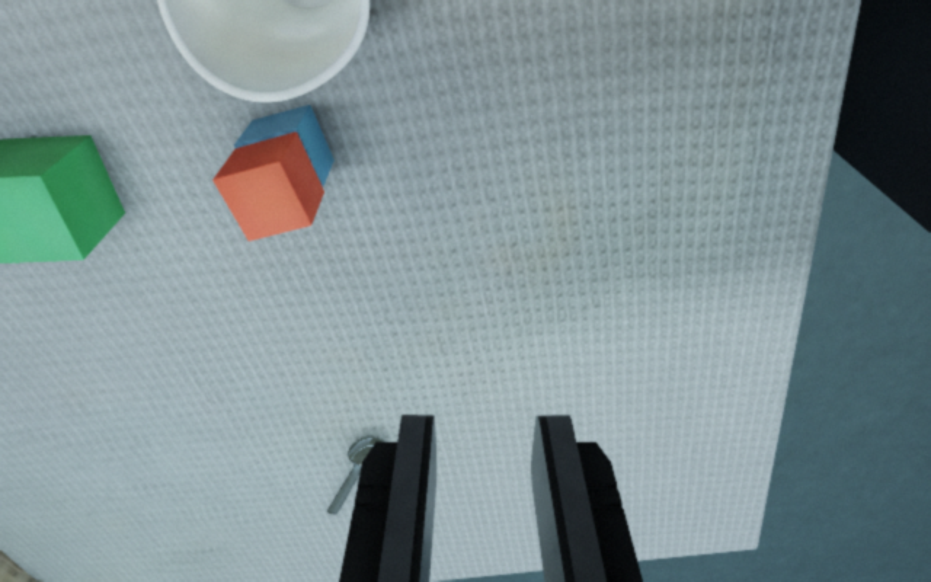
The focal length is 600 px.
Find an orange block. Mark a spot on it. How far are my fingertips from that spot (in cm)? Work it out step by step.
Where the fingertips would meet: at (485, 468), depth ≈ 12.5 cm
Orange block: at (265, 178), depth ≈ 27.8 cm
Ahead = object depth - fingertip depth = 27.8 - 12.5 = 15.3 cm
Right of the fingertips ≈ -9.7 cm
Down from the fingertips ≈ -8.9 cm
Distance = sqrt(ahead^2 + right^2 + down^2) = sqrt(15.3^2 + (-9.7)^2 + (-8.9)^2) = 20.2 cm
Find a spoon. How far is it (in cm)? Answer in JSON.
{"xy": [357, 459], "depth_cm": 50.6}
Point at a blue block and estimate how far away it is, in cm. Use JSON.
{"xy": [312, 128], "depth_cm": 32.1}
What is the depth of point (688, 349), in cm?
43.8
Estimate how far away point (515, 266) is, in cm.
39.3
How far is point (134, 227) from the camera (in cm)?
37.4
